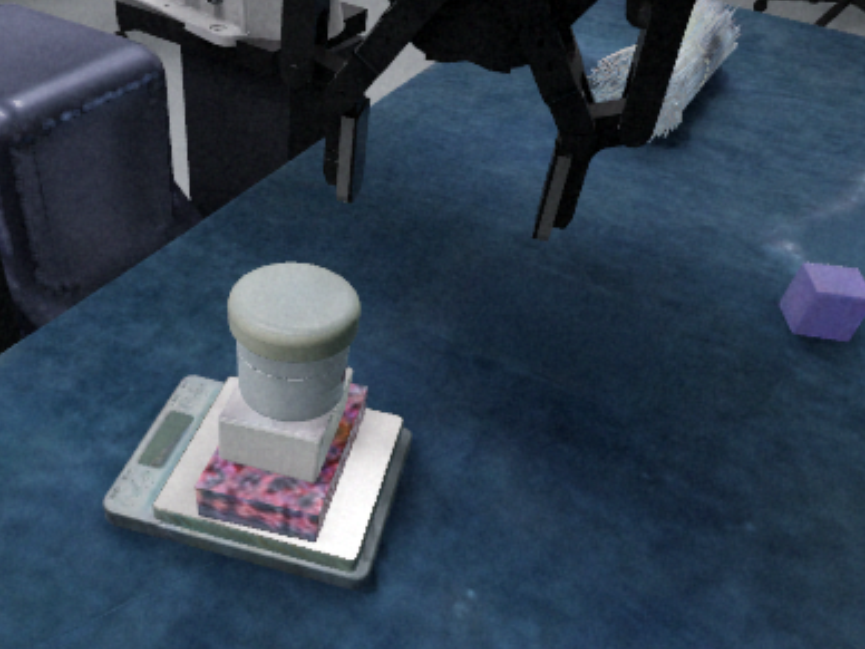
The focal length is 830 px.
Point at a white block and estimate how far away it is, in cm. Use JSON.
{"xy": [257, 433], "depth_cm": 36.5}
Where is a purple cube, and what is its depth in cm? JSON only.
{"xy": [817, 299], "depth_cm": 53.1}
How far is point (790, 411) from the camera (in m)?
0.49
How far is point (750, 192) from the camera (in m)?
0.69
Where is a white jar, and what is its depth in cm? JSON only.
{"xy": [293, 386], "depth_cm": 34.7}
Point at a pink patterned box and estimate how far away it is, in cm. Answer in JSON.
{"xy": [302, 502], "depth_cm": 36.8}
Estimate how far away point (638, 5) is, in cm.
27.6
